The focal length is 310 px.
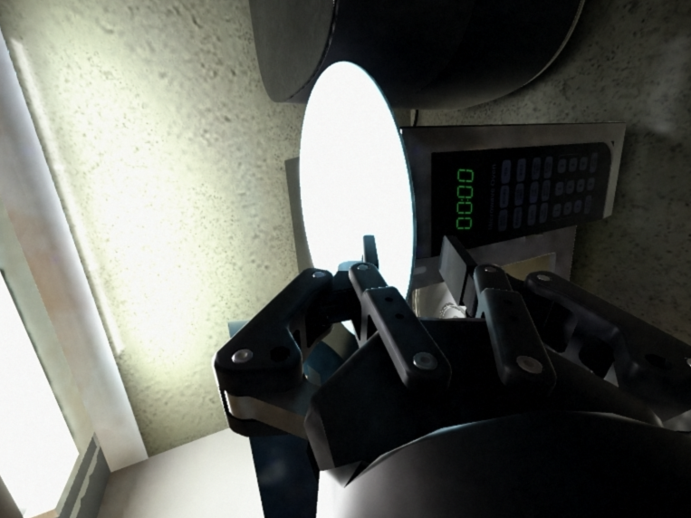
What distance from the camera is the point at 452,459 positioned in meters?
0.041

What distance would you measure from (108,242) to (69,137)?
0.483 feet

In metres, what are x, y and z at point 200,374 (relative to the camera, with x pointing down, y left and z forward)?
(0.215, 0.269, 0.567)

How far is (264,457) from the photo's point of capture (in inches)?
8.63

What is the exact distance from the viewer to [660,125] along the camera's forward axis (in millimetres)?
288

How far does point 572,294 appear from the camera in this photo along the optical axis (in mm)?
109

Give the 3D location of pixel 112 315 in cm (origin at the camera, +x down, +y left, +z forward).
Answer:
(9.0, 37.0, 48.5)

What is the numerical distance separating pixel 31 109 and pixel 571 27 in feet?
2.108

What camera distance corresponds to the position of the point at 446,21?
0.885 feet

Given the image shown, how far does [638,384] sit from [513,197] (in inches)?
7.53

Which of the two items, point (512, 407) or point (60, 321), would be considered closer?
point (512, 407)

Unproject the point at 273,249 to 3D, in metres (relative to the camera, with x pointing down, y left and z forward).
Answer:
(-0.017, 0.134, 0.565)

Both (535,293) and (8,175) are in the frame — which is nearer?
(535,293)

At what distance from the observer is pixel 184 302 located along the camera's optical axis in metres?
0.524

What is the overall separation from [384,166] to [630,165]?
0.939 ft

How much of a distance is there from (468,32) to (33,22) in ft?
1.670

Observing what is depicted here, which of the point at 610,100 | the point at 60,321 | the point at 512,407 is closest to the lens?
the point at 512,407

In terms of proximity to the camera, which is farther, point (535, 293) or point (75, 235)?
point (75, 235)

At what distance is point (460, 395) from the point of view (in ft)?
0.242

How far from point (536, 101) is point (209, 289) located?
56.2cm

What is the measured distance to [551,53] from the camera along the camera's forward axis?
0.334m

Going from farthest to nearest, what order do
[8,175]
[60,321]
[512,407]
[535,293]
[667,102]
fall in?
1. [60,321]
2. [8,175]
3. [667,102]
4. [535,293]
5. [512,407]

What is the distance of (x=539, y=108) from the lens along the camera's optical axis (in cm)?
38.5
